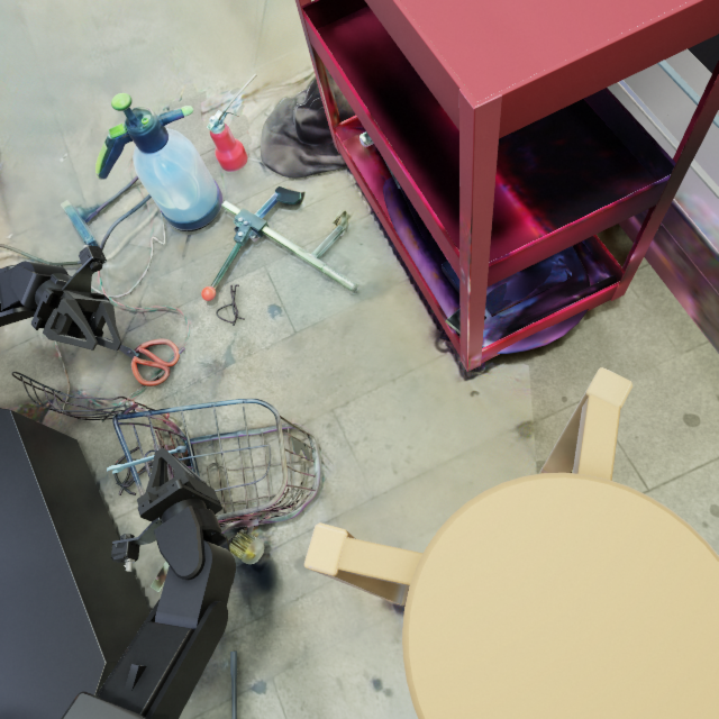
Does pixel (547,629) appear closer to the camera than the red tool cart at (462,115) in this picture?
yes
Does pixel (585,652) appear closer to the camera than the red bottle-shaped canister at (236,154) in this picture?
yes
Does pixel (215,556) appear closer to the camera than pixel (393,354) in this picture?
yes
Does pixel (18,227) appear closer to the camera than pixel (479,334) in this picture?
no
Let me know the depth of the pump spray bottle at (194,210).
143.0 centimetres
